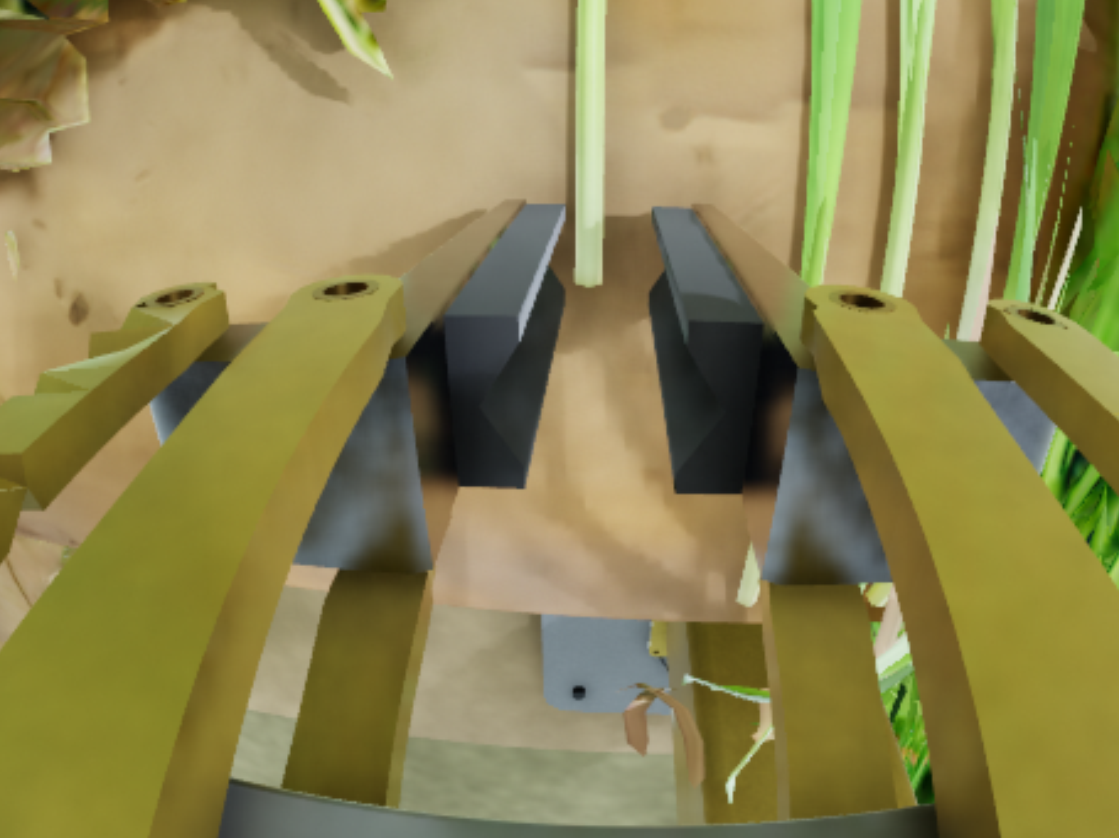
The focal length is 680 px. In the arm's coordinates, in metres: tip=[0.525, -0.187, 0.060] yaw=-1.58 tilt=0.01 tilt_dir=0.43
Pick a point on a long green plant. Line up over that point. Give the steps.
Long green plant: at (589, 1)
Spot straight below the gripper: (608, 244)
Error right in the image ≈ -0.004 m
Error up in the image ≈ 0.050 m
Image right, in the arm's axes = (cos(yaw), sin(yaw)) = (cos(-1.58), sin(-1.58)) = (-0.009, -1.000)
Image up, in the arm's axes = (-sin(yaw), cos(yaw)) = (1.000, -0.009)
Move = error right × image right + error up × image up = -0.004 × (-0.009, -1.000) + 0.050 × (1.000, -0.009) = (0.050, 0.004) m
Target = tip + move = (0.525, -0.187) + (0.050, 0.004) = (0.575, -0.183) m
Distance to move = √(0.050² + 0.004²) = 0.050 m
Lined up already (within 0.02 m)? 0.050 ≥ 0.02, so no
